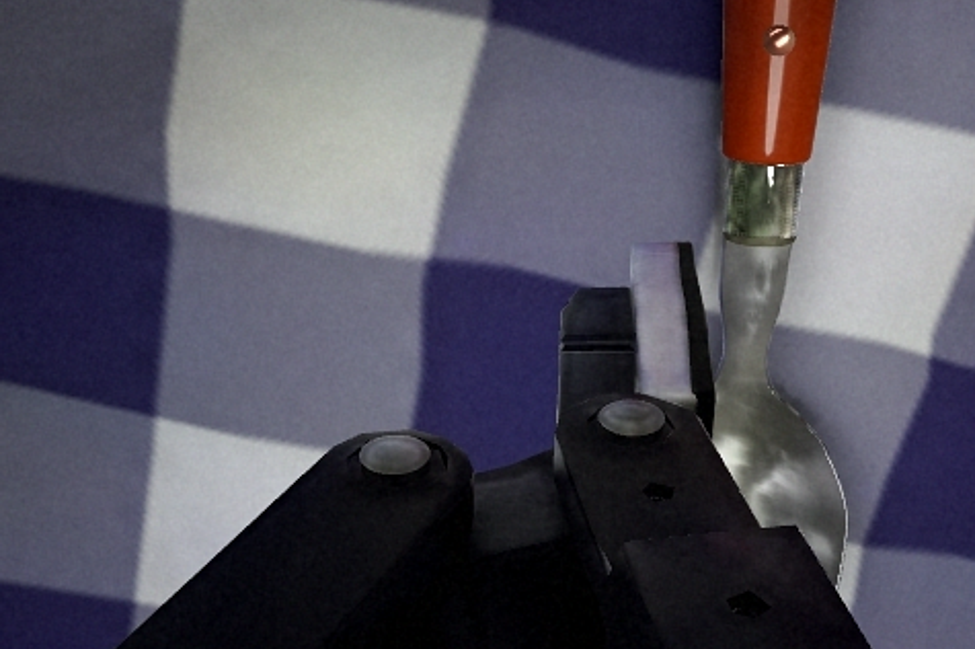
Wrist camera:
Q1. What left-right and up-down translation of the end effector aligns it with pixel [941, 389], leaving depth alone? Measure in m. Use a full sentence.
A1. In its own frame, the gripper should go toward pixel [941, 389] by 0.03 m right and 0.06 m down.

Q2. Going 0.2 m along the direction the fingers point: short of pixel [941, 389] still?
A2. No.

